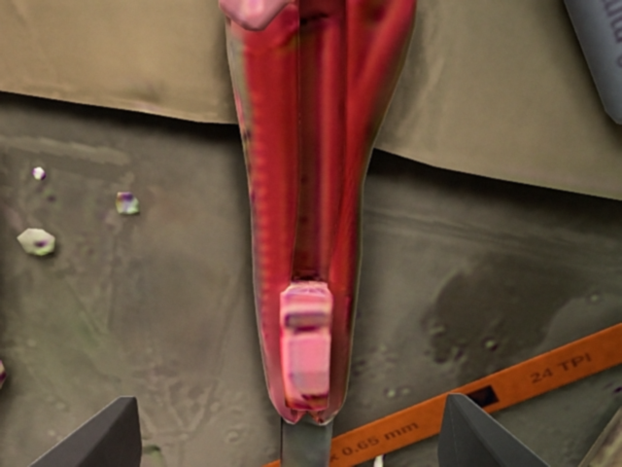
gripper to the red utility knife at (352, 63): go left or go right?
right

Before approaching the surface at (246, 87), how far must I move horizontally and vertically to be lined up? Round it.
left by 1 centimetre / up by 5 centimetres

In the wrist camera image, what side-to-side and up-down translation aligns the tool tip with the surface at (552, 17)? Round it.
right by 6 centimetres / up by 6 centimetres

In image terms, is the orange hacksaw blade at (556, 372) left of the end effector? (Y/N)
N

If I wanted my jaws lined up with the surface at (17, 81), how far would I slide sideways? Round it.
left by 7 centimetres

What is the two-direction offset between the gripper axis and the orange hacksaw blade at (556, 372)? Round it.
right by 8 centimetres / down by 5 centimetres

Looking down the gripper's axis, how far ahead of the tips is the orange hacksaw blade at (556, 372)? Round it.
~7 centimetres

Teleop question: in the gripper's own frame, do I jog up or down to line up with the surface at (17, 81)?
up

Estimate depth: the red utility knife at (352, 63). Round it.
~14 centimetres

